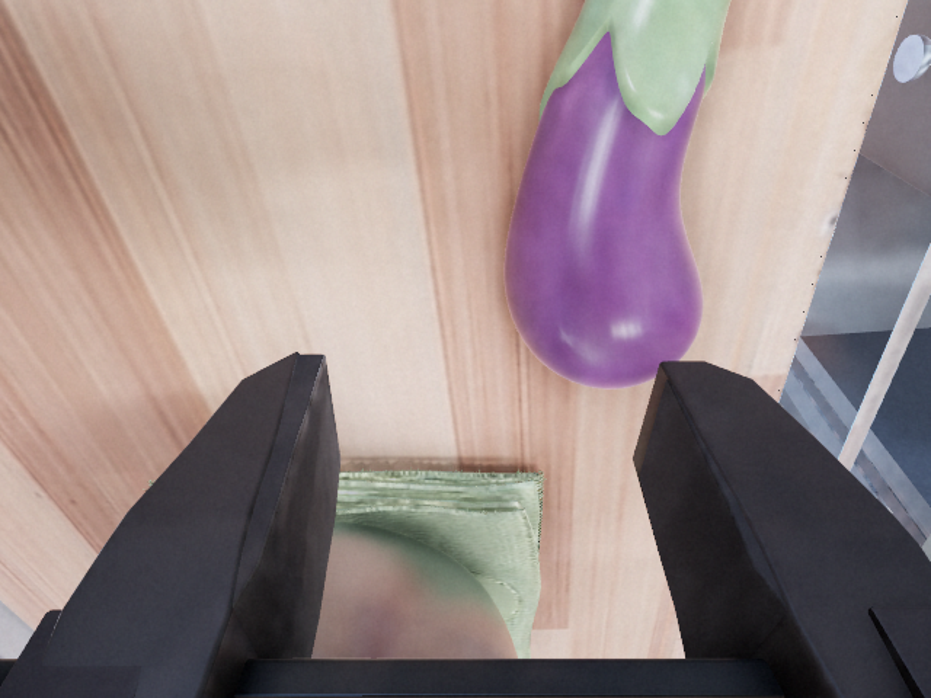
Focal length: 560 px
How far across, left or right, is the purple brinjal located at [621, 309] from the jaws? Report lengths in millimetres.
right 23 millimetres
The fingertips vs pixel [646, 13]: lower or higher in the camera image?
lower
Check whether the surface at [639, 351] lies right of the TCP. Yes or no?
yes
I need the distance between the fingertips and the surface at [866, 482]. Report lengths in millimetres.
~369 millimetres
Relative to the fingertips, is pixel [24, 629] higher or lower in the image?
lower
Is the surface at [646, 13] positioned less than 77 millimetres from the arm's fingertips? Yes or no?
yes
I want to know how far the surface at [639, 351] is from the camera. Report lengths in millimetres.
~100 millimetres
